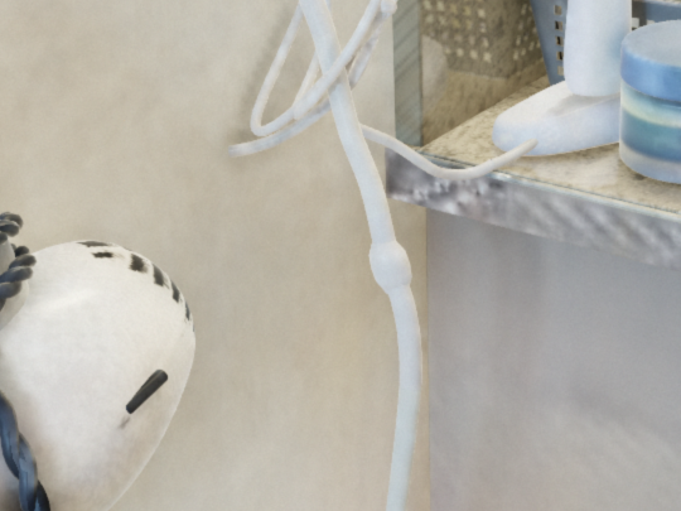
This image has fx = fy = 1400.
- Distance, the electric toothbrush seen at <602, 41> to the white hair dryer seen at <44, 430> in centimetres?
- 33.3 centimetres
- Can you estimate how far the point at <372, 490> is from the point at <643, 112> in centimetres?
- 25.8 centimetres
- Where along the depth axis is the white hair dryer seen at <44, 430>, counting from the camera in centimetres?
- 41.9 centimetres
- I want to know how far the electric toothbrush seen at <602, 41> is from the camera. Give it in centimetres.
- 63.2 centimetres
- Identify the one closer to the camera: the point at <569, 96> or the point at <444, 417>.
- The point at <569, 96>
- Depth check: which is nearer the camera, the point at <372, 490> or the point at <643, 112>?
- The point at <643, 112>
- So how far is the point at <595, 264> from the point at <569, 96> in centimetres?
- 8.1 centimetres
